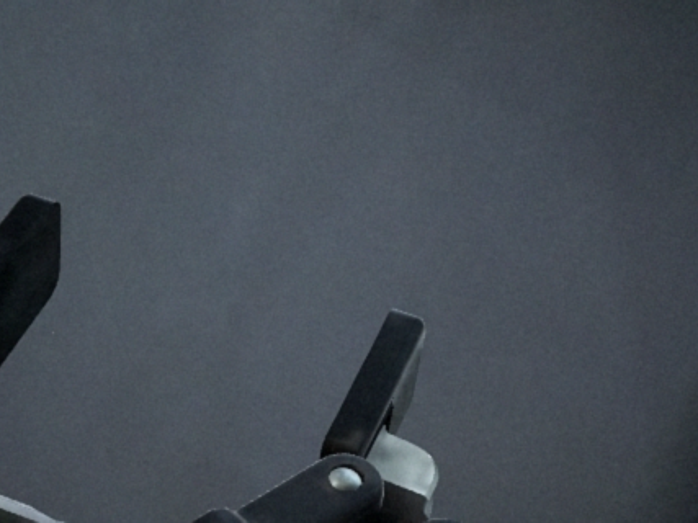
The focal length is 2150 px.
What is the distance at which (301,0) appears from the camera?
656 millimetres

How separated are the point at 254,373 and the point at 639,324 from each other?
0.356ft

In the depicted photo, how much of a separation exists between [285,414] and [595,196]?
11.1 centimetres

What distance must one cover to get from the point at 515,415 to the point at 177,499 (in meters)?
0.10

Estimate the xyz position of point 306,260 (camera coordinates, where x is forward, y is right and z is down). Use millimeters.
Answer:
(614, -12, 0)

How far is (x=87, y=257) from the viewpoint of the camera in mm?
617

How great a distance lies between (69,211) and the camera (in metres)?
0.62

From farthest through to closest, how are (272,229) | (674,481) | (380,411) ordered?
(272,229), (674,481), (380,411)

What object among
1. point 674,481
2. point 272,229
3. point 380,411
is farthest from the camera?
point 272,229

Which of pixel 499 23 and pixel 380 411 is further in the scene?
pixel 499 23

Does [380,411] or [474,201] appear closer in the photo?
[380,411]

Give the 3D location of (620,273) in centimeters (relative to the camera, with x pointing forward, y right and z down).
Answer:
(60.8, 7.7, 0.3)

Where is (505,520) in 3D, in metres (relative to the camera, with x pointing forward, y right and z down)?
(0.575, 0.042, 0.069)

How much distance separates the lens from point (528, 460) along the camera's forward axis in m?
0.58

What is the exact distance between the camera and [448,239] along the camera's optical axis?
0.62 meters

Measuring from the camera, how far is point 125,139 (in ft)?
2.08

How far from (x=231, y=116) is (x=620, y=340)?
13.4 cm

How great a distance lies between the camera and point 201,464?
1.921 feet

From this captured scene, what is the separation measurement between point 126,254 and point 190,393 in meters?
0.05

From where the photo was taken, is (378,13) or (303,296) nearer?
(303,296)

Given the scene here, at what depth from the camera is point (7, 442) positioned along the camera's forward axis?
59.1cm

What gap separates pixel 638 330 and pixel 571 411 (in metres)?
0.03

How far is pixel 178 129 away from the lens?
636mm
